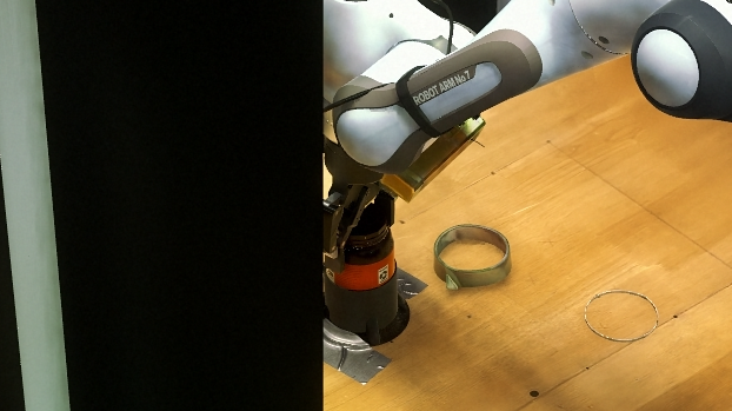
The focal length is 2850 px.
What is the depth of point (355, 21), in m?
2.764
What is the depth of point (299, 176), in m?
1.751
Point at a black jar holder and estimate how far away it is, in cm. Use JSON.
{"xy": [345, 315], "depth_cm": 302.4}
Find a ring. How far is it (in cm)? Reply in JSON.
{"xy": [493, 272], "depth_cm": 308.9}
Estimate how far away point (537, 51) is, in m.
2.582
